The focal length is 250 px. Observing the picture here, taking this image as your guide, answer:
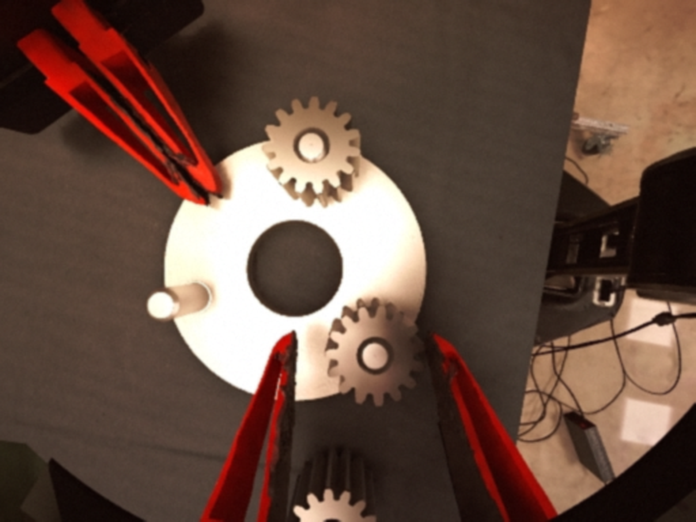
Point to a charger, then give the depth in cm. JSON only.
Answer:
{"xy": [592, 445], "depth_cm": 92.1}

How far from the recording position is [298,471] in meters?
0.136

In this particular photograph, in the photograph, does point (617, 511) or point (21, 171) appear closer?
point (617, 511)

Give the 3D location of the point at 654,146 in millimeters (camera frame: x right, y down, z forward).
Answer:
(1272, -477, 1034)

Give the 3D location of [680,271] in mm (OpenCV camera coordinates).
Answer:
(377, 12, 283)

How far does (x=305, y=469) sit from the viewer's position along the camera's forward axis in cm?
13.0

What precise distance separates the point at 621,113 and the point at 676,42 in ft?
1.236

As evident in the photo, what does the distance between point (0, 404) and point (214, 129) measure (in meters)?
0.193

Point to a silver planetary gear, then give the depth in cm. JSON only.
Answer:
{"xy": [344, 332], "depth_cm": 10.6}

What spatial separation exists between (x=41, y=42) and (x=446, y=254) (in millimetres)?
188

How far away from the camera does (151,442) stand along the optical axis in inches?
5.40

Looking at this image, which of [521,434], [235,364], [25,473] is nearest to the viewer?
[25,473]

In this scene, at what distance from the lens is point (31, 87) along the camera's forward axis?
4.08 inches

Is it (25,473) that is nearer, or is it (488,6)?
(25,473)

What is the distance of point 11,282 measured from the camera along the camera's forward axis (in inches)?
5.48

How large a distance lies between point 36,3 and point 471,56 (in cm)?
18.5

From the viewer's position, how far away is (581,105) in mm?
1039

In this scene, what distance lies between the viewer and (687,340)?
3.345 feet

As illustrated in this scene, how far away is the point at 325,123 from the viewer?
0.105 m
